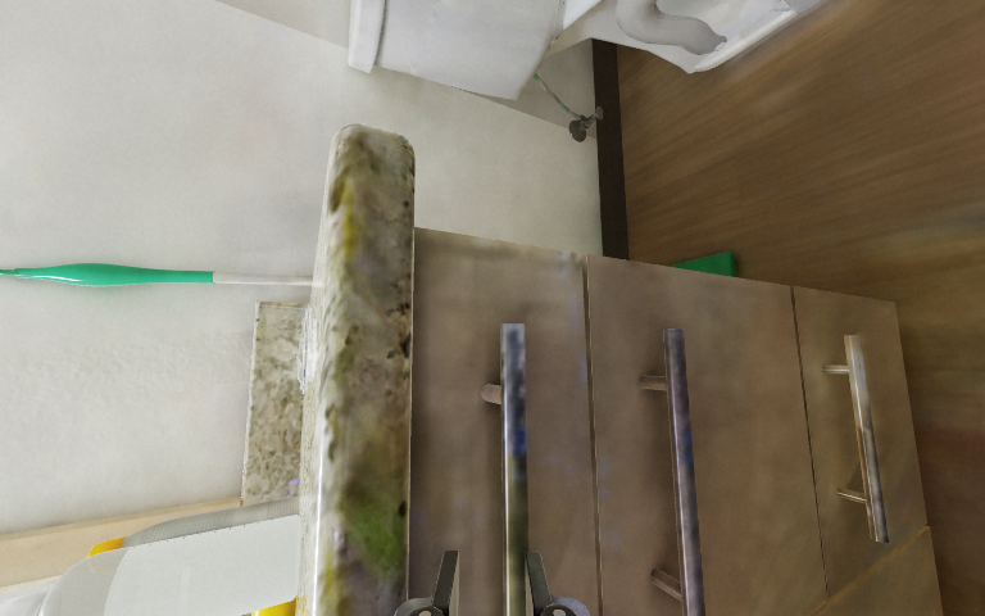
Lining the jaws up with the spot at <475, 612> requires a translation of 0.9 centimeters left and 3.0 centimeters down.
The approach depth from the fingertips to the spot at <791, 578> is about 16.5 centimeters.
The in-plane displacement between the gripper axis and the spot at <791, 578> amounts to 26.0 centimeters right and 9.6 centimeters down.
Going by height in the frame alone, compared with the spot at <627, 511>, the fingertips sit lower.
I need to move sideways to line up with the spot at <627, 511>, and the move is 8.7 centimeters right.
